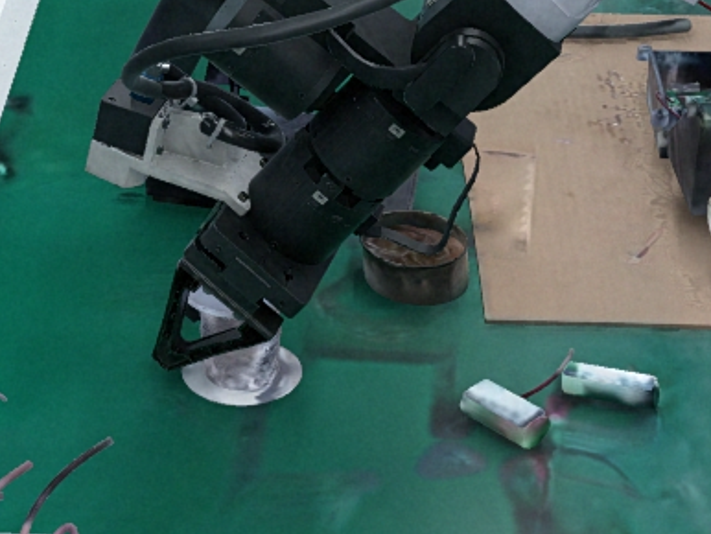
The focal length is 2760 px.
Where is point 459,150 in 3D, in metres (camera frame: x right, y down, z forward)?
(0.052, -0.059, 1.391)

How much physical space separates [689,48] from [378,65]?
1.781ft

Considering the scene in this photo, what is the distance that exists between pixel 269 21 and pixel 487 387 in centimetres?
24.0

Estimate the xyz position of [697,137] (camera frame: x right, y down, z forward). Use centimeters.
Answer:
(19.8, -7.5, 160.2)

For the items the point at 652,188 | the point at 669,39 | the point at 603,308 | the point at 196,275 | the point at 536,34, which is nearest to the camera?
the point at 536,34

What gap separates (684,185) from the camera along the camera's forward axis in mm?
1638

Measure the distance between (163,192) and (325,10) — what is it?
0.362 meters

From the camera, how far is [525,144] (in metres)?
1.720

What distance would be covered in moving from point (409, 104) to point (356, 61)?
3.4 cm

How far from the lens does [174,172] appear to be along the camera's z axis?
1.424 meters

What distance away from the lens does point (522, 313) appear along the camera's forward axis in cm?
155.5

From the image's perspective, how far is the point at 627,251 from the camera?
1.617 metres

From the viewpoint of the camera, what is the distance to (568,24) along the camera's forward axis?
4.356 feet

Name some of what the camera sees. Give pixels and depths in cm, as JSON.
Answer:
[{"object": "white green battery", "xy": [509, 406], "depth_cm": 144.9}]

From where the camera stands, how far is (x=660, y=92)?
5.611 feet

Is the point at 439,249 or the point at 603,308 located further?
the point at 603,308

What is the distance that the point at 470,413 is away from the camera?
1.463 m
